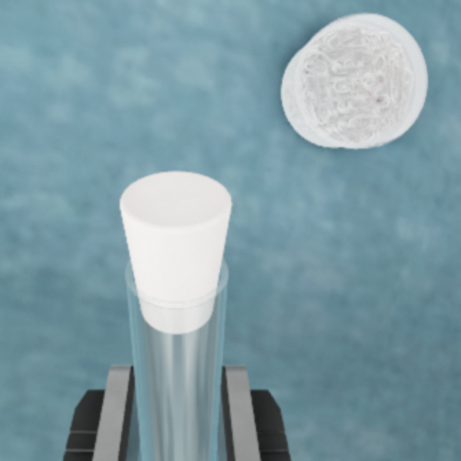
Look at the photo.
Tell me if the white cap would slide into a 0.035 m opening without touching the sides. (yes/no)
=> Yes
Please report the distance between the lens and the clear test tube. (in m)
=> 0.090
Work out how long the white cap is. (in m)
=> 0.024
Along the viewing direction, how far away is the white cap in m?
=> 0.076
